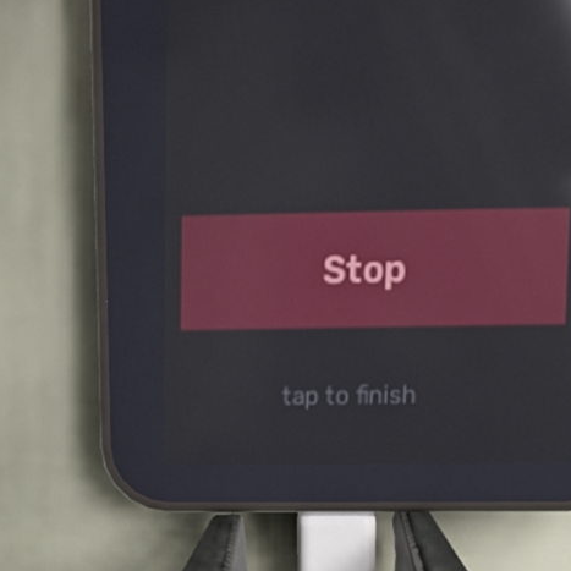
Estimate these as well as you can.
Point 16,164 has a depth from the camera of 109 mm.
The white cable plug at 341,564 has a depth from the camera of 91 mm.
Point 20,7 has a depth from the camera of 108 mm.
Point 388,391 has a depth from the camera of 88 mm.
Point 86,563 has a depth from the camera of 110 mm.
